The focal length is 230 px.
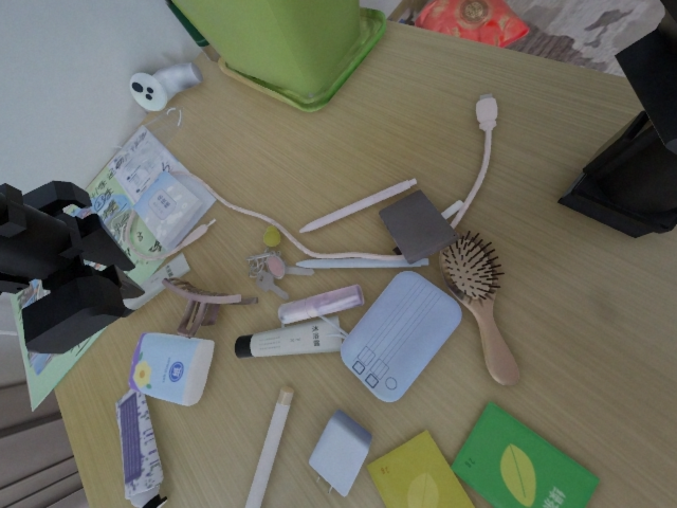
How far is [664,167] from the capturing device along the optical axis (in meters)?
0.142

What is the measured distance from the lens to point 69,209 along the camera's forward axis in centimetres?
45.1

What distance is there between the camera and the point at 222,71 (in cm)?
41.9

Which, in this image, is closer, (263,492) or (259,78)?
(263,492)

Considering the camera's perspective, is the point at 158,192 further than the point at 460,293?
Yes

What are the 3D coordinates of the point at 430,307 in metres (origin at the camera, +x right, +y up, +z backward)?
(0.080, -0.047, -0.199)

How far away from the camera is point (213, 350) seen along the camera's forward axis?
0.271 m

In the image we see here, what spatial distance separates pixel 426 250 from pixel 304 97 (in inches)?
11.61

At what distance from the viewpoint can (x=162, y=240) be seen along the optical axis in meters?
0.337

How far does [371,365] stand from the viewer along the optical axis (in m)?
0.201

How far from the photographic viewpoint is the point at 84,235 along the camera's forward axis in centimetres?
25.2

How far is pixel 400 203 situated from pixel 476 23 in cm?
143.5

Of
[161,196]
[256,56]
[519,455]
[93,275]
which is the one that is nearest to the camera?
[519,455]

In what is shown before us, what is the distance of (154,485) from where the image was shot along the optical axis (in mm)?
240

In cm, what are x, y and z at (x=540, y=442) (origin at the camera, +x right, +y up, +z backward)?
(15.5, -14.5, -17.4)

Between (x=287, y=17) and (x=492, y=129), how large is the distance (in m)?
0.249

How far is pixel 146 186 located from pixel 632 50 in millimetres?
560
